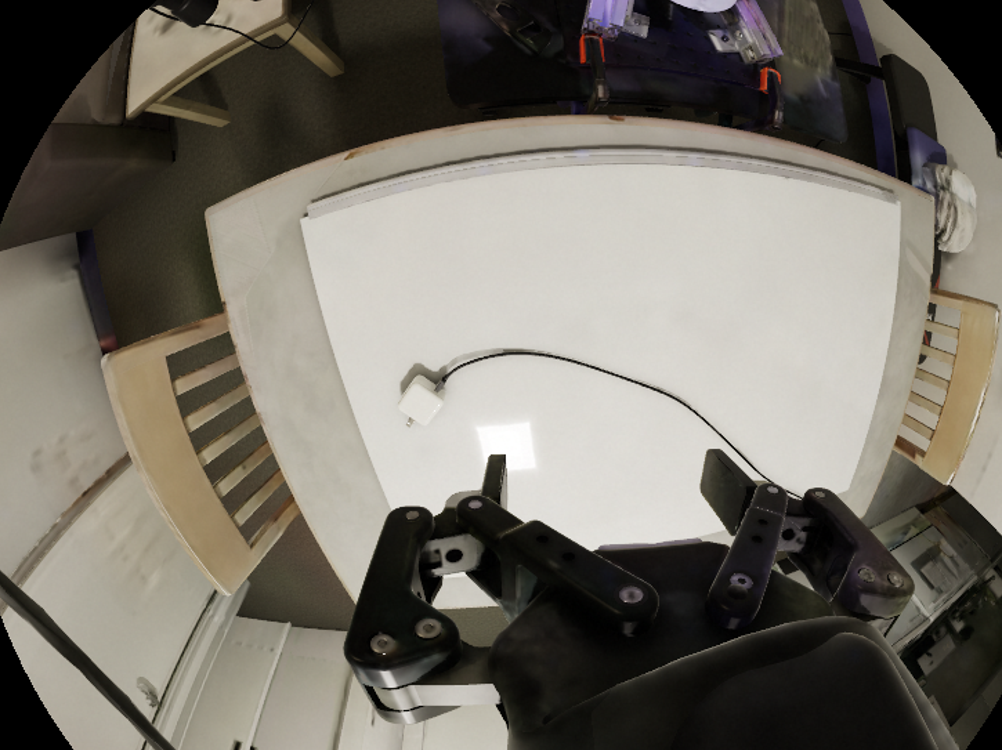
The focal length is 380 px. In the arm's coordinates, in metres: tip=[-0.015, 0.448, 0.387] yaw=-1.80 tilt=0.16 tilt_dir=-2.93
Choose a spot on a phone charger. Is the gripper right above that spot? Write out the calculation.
Phone charger: at (420, 401)
Where the gripper would land: (540, 318)
Error right in the picture ≈ -0.144 m
Error up in the picture ≈ -0.084 m
Picture right, in the arm's axes = (cos(yaw), sin(yaw)) = (cos(-1.80), sin(-1.80)) = (-0.227, -0.974)
Picture up, in the arm's axes = (-sin(yaw), cos(yaw)) = (0.974, -0.227)
Move = error right * picture right + error up * picture up = -0.144 * (-0.227, -0.974) + (-0.084) * (0.974, -0.227) = (-0.049, 0.159) m
Goal = tip + move = (-0.015, 0.448) + (-0.049, 0.159) = (-0.064, 0.607) m
Length of the move = sqrt((-0.049)^2 + 0.159^2) = 0.166 m
Lined up (within 0.02 m)? 0.166 >= 0.02, so no
